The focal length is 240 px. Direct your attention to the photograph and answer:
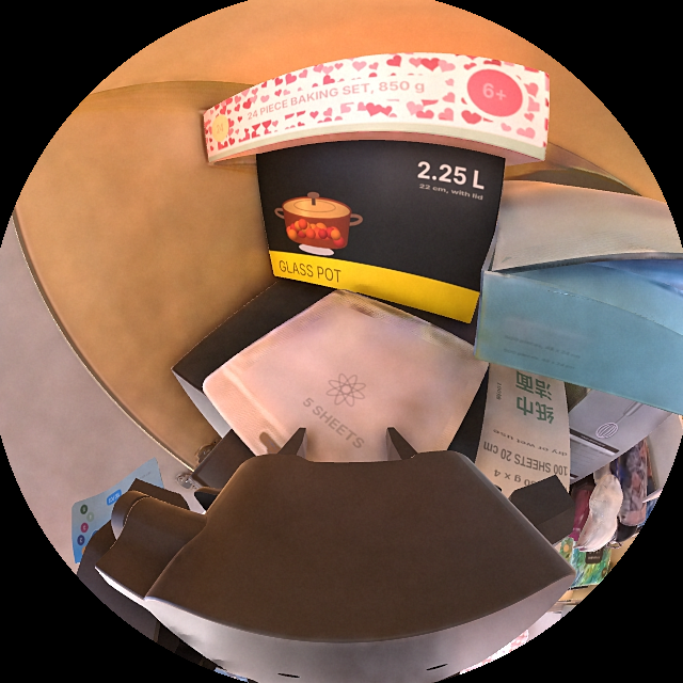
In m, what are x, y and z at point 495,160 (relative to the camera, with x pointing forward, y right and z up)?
(0.132, 0.126, 0.148)

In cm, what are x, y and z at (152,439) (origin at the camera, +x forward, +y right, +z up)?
(22.3, -23.7, -12.2)

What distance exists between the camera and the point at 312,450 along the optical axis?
139mm

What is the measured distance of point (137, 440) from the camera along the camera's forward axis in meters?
0.20

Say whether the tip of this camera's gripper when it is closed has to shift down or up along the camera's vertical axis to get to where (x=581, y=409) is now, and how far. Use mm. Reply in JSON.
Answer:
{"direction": "down", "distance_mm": 20}

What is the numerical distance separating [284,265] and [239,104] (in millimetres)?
219

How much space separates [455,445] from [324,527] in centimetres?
15.9

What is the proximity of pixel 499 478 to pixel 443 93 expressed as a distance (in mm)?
268

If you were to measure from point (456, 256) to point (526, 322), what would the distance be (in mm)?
135

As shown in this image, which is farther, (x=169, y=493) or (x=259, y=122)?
(x=259, y=122)

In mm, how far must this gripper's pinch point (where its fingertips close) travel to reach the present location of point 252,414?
66

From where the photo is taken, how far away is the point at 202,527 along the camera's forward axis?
19 mm

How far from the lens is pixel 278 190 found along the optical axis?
24.7cm

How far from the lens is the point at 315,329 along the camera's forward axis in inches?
8.32

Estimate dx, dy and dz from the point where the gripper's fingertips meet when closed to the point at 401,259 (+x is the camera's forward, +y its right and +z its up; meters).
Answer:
(0.094, 0.059, 0.142)

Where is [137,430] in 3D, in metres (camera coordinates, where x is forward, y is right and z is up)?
(0.200, -0.238, -0.104)

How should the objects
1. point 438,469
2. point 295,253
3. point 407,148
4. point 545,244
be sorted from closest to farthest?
point 438,469 < point 545,244 < point 407,148 < point 295,253

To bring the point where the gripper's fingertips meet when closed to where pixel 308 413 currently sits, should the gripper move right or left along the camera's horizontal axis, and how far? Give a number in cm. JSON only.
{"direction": "left", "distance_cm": 2.5}

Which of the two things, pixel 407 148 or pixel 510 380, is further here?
pixel 510 380

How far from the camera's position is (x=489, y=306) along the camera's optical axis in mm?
104

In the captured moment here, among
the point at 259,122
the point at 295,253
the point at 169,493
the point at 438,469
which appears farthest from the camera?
the point at 295,253

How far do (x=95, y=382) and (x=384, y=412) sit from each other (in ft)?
0.86

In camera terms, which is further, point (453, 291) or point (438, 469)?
point (453, 291)

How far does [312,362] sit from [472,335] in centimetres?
16.9

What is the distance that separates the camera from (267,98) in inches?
4.42

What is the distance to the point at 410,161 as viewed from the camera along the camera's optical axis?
6.64 inches

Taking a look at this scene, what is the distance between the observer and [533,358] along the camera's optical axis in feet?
0.34
